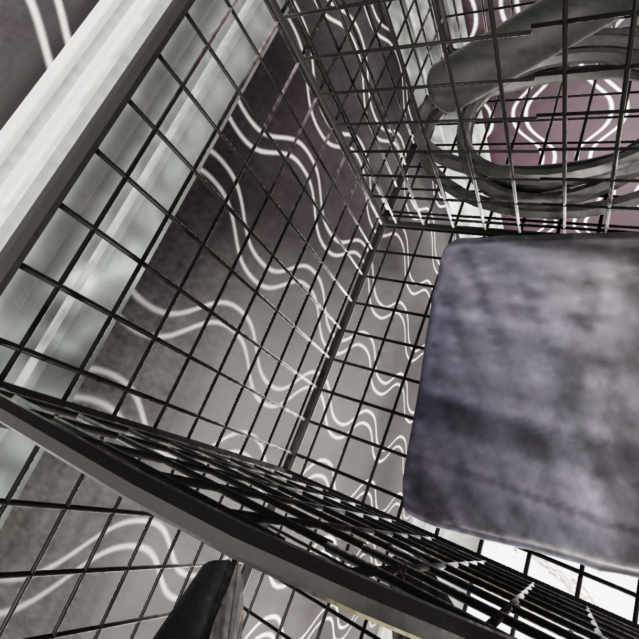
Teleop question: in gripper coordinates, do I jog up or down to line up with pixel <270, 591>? It's down.
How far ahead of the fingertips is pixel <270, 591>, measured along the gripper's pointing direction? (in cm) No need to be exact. Something like 10 cm.
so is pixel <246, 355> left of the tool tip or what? Yes.
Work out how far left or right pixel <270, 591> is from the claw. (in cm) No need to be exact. 3 cm to the left, roughly.
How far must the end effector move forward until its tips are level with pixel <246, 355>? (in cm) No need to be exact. Estimated 11 cm.
